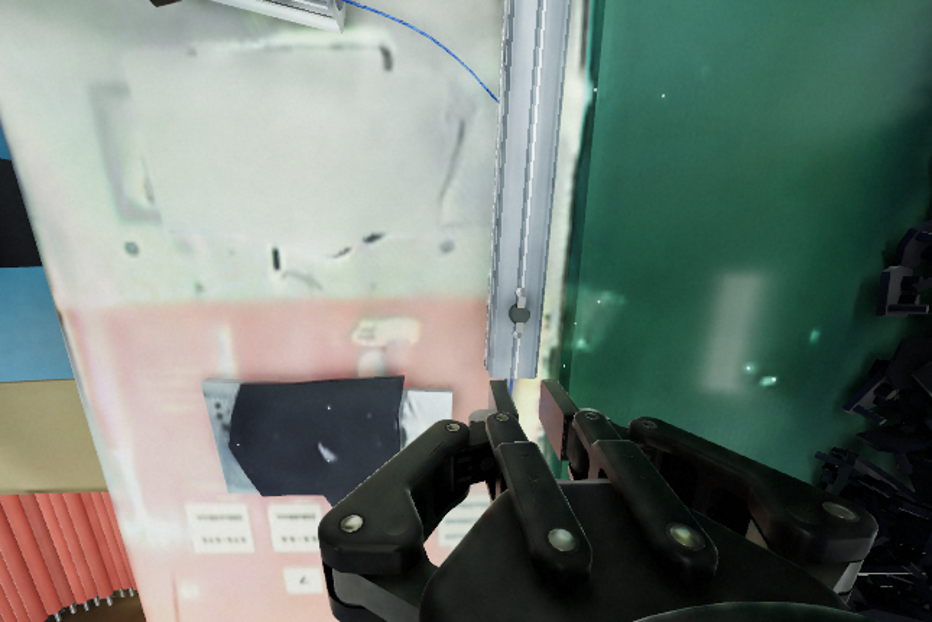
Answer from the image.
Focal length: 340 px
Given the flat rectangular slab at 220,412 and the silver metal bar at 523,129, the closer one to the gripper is the silver metal bar.
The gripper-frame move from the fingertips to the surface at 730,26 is 0.130 m right, 0.198 m up and 0.079 m forward.
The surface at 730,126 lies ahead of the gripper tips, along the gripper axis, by 0.078 m.
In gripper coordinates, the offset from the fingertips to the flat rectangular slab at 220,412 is 0.196 m left, 0.037 m down and 0.059 m forward.
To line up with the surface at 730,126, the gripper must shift right.
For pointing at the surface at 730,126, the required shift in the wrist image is up.
